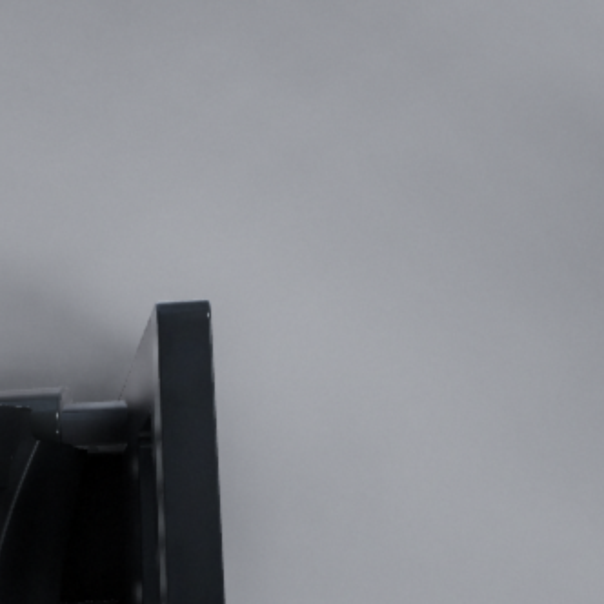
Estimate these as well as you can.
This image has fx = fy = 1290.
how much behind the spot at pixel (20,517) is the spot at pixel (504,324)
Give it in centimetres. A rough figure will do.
around 4 cm
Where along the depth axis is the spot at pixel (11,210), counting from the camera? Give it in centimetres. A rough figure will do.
around 27 cm
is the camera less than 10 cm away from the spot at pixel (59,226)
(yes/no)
no
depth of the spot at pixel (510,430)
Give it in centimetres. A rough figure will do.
around 27 cm
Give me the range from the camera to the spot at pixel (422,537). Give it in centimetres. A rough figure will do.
around 26 cm
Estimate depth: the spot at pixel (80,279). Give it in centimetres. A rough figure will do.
around 27 cm
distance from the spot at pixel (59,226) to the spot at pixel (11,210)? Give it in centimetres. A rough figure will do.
around 1 cm
